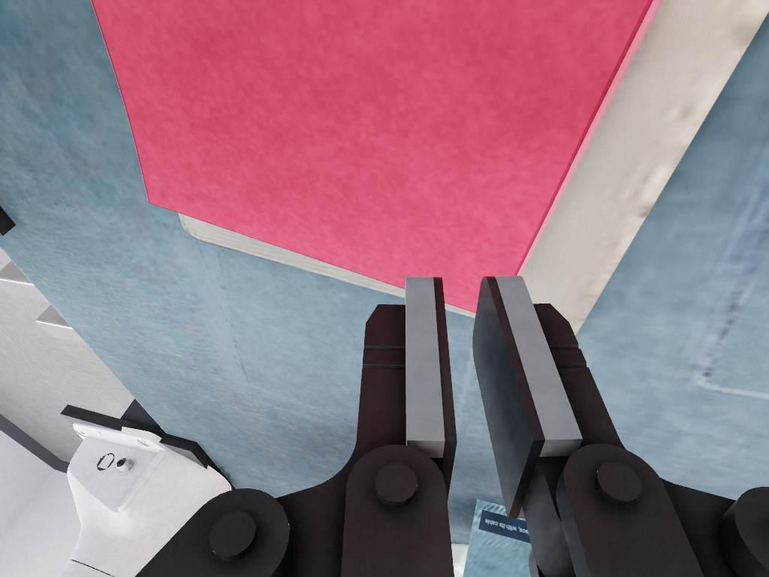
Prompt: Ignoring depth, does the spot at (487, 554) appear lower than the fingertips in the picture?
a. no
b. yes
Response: b

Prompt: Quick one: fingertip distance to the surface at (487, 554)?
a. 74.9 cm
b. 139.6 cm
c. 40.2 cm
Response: c

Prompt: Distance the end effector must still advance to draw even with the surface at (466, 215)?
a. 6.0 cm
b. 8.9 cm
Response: b

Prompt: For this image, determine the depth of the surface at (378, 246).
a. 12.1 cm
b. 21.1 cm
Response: b

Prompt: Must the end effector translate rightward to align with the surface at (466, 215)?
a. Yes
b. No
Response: a

